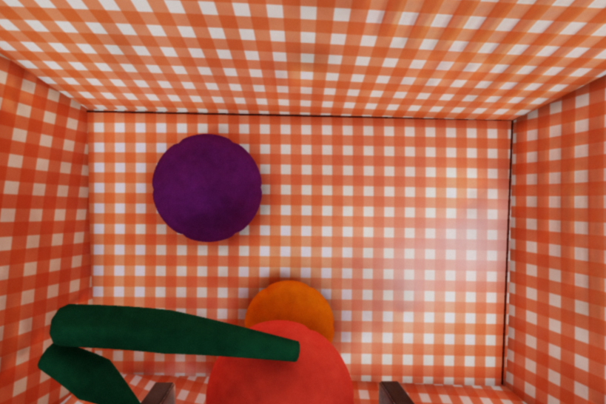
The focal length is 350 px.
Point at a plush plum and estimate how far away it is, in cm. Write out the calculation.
Position in the image: (206, 189)
Opposite edges: (207, 133), (207, 241)
Size in pixels = 241 - 133 = 108 px
True size ≈ 4.7 cm
Distance = focal length * true size / size in pixels = 350 * 4.7 / 108 = 15.2 cm
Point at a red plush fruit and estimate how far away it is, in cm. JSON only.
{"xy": [302, 380], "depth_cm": 10.5}
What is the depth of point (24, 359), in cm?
13.9
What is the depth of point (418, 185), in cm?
17.4
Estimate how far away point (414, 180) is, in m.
0.17
